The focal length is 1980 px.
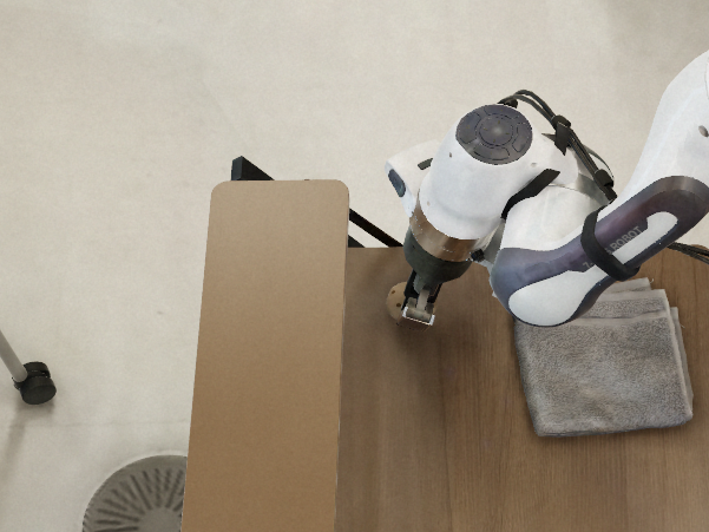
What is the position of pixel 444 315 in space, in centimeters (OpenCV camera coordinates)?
(9.8, 5.4, 217.1)

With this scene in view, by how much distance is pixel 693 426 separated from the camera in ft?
6.817

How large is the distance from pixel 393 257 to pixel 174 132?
1.098 metres

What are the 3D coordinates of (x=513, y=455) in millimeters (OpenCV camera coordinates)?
(167, 199, 2071)

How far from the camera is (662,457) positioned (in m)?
2.060

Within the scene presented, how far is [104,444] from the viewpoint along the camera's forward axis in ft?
9.588

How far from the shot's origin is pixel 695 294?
2.168 meters

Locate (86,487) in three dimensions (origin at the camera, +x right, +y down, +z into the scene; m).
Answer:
(-0.389, 0.322, 2.883)

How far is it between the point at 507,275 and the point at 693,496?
1.176 feet

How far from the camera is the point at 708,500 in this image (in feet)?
6.658

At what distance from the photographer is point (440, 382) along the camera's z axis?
6.971 ft

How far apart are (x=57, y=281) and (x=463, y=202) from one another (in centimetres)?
133.2

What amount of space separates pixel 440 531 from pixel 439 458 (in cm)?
8.5

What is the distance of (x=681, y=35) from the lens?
3290 mm

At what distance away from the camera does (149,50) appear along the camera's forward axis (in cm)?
334.2

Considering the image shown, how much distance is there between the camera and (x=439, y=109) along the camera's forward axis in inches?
127.35
